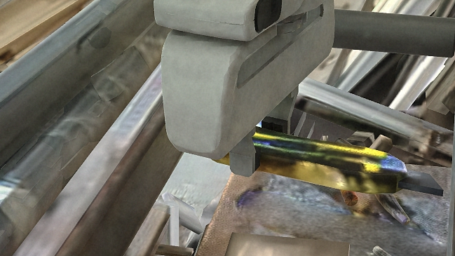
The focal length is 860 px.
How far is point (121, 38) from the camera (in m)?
2.14
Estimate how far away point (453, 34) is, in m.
0.75
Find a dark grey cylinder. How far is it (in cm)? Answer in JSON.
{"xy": [418, 42], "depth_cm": 75.8}
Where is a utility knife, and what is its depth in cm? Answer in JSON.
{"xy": [380, 178], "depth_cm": 58.9}
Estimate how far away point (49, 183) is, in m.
1.65
